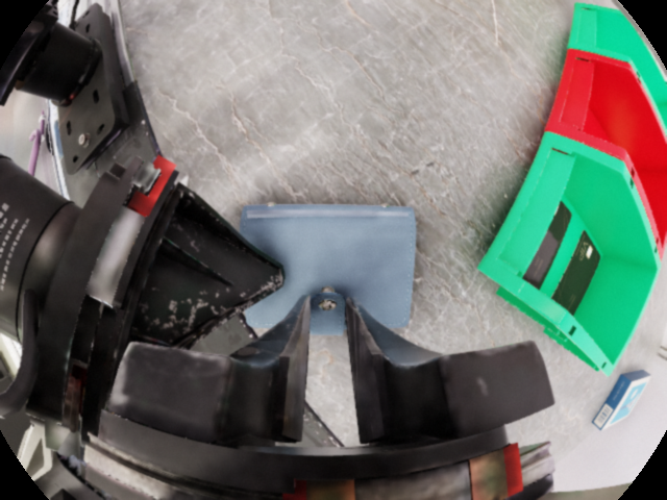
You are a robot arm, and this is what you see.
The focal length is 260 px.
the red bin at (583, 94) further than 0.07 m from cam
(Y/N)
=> Y
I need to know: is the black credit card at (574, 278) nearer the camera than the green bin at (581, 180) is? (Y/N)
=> N
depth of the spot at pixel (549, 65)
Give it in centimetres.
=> 14.6
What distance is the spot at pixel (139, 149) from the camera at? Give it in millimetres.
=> 155
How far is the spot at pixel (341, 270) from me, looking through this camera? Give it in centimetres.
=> 15.3
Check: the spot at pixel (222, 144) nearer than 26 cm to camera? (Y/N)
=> Y
